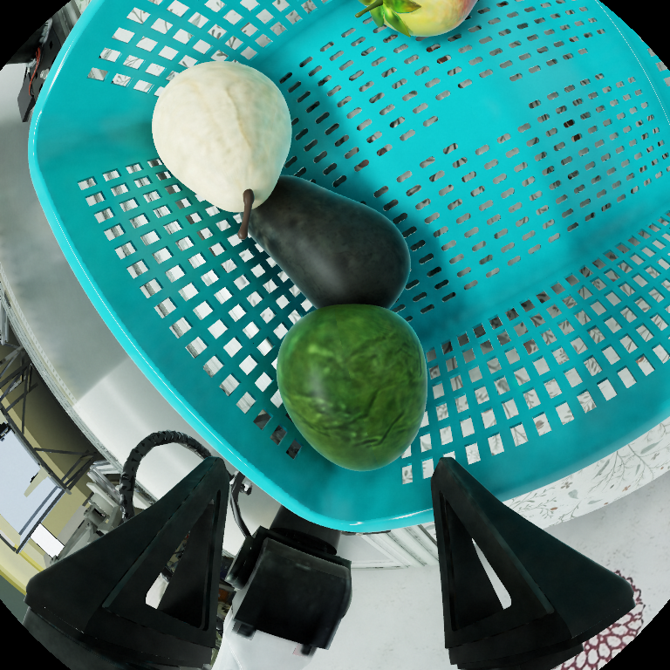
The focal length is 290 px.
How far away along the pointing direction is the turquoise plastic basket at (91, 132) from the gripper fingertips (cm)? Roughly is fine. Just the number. 6
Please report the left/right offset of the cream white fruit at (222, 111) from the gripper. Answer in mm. left: 40
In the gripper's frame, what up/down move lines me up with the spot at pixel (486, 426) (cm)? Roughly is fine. down: 7
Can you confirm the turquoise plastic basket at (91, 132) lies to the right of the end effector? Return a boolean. False
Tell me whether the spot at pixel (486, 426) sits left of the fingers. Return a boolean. False
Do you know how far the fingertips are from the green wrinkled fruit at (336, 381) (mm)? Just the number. 35
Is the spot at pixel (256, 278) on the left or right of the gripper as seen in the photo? left
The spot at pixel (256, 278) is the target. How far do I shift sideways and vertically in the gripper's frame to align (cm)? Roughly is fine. left: 4; up: 5
